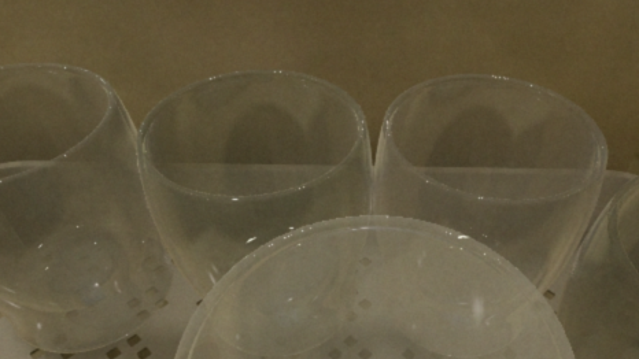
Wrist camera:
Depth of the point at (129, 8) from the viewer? The camera is 20.9 centimeters from the point at (129, 8).
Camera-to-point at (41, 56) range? It's roughly 22.6 centimeters from the lens.
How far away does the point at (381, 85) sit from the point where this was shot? The depth is 22.0 centimeters.
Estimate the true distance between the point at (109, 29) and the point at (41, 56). Roughly 3.3 centimeters in a straight line.
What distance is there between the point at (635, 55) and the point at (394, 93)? 10.2 centimeters
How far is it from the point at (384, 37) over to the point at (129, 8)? I'd say 9.9 centimeters.
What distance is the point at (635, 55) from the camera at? Roughly 20.1 centimeters.
